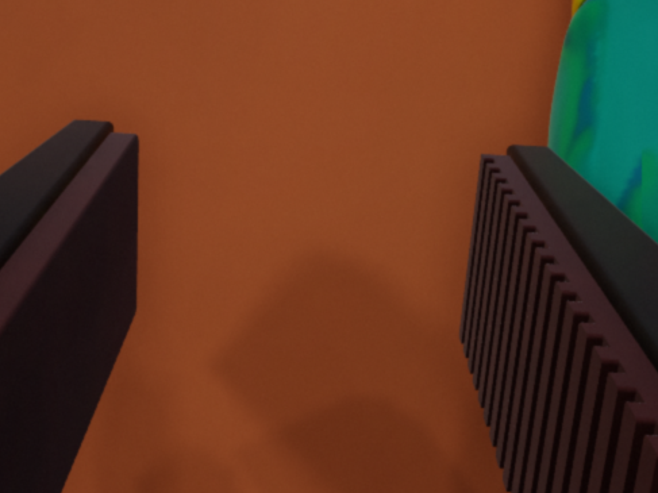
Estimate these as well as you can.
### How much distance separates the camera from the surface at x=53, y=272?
The camera is 0.083 m from the surface at x=53, y=272.

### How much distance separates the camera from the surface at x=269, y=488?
The camera is 0.142 m from the surface at x=269, y=488.

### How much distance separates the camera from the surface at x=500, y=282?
The camera is 0.109 m from the surface at x=500, y=282.

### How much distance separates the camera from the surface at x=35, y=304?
The camera is 0.078 m from the surface at x=35, y=304.

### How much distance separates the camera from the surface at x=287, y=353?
The camera is 0.147 m from the surface at x=287, y=353.

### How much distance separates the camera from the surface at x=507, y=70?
The camera is 0.157 m from the surface at x=507, y=70.

